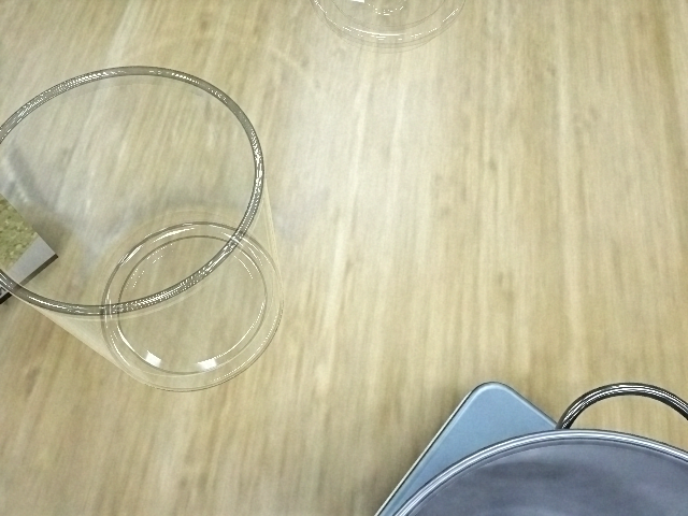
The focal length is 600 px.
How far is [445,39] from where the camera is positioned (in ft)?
1.107

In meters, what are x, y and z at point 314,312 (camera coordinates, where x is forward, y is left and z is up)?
(0.266, 0.013, -0.024)

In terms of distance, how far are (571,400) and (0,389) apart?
0.783 ft

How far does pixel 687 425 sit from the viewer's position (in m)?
0.245

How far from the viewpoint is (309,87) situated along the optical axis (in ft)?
1.055

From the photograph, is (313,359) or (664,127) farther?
(664,127)

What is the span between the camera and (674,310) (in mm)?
267

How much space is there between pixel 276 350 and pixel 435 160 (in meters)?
0.125

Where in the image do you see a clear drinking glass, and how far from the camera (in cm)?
(172, 180), 25.1 cm

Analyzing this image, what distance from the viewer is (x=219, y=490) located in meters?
0.233

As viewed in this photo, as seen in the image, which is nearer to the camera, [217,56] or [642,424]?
[642,424]

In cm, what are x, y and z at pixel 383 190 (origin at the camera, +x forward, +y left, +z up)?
(29.4, -1.9, 3.3)

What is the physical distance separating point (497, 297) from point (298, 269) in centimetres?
9.1

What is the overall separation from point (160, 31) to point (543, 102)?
8.50 inches

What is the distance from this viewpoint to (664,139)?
308mm

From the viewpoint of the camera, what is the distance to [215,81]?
32.3 cm

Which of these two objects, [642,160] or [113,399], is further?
[642,160]

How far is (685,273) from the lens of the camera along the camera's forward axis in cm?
27.5
